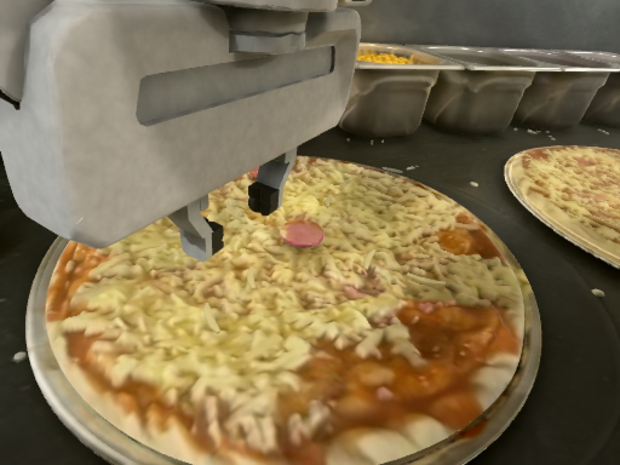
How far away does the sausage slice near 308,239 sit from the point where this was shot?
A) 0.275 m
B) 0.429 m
A) 0.275 m
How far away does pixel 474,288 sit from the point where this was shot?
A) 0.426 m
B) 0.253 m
B) 0.253 m
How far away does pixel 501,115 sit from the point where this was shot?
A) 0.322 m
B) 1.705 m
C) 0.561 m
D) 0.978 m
C) 0.561 m
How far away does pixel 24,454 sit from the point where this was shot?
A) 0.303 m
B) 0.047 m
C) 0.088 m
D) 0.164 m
D) 0.164 m
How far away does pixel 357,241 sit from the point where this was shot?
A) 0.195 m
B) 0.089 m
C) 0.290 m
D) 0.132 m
C) 0.290 m
